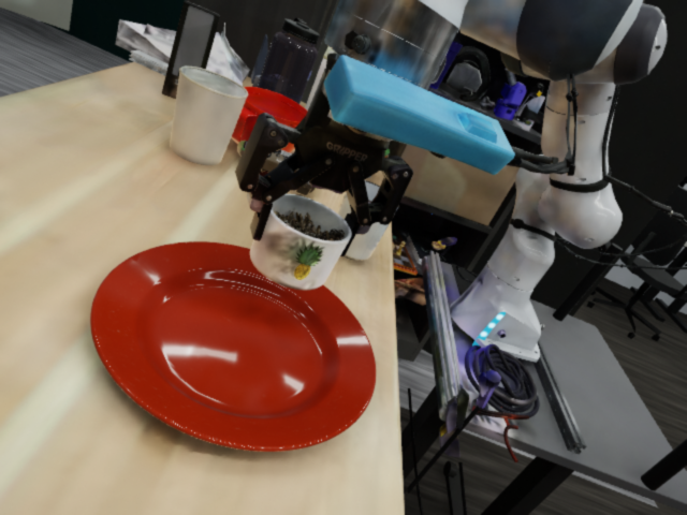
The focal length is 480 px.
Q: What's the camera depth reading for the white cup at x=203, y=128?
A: ~27 inches.
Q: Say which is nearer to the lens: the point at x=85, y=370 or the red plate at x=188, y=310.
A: The point at x=85, y=370.
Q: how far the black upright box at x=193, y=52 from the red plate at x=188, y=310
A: ~24 inches.
